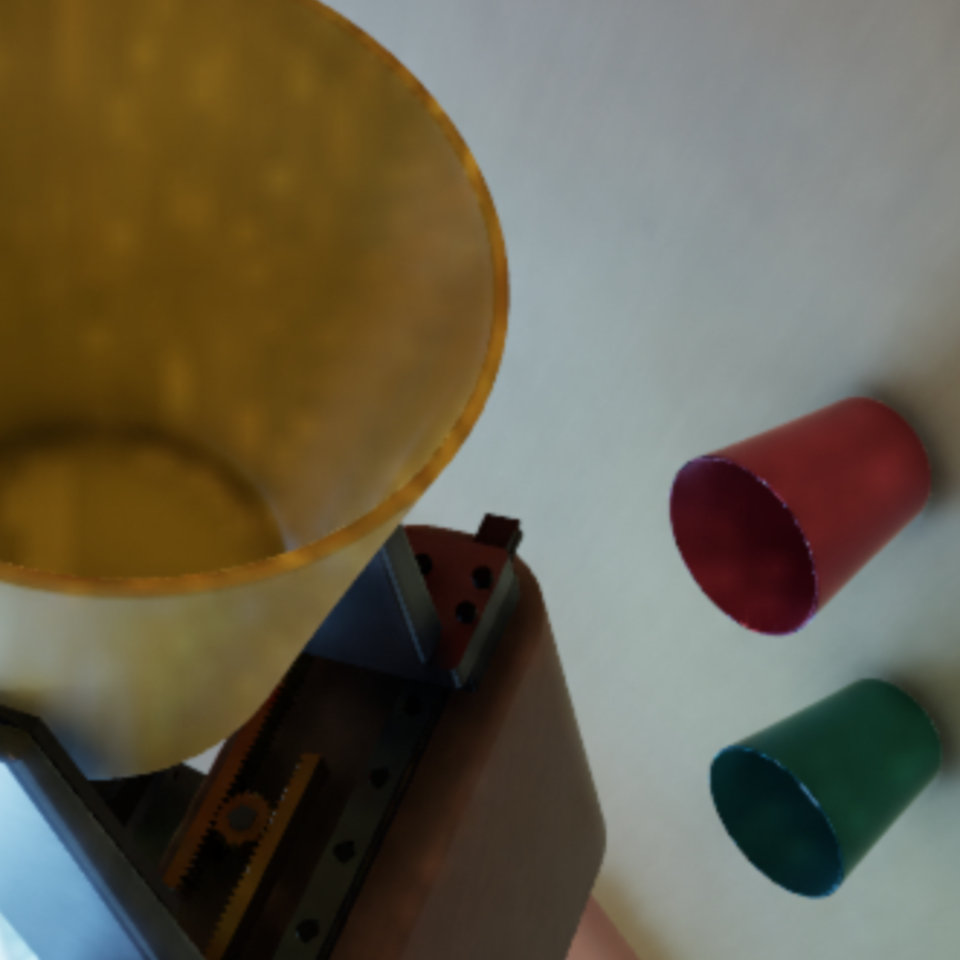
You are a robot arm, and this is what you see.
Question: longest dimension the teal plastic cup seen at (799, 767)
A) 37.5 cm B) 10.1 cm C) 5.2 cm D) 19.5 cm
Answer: B)

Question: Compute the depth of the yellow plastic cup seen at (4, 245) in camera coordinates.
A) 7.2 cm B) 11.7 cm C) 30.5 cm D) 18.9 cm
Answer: D)

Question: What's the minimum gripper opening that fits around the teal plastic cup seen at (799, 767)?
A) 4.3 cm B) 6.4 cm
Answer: B)

